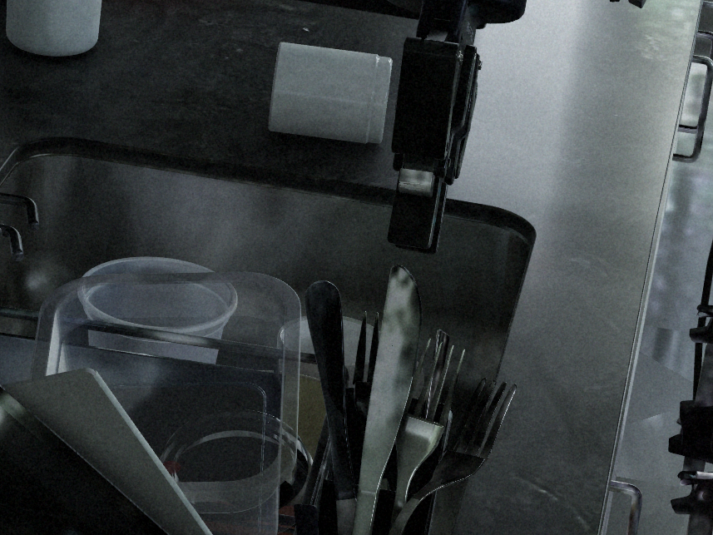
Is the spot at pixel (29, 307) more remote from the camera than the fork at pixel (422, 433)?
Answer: yes
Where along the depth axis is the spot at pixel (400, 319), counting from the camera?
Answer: approx. 145 cm
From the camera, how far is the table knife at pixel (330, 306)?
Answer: approx. 146 cm
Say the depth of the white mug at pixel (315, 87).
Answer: approx. 220 cm
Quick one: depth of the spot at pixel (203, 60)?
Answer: approx. 236 cm
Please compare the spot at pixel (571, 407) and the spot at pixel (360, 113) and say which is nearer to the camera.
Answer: the spot at pixel (571, 407)
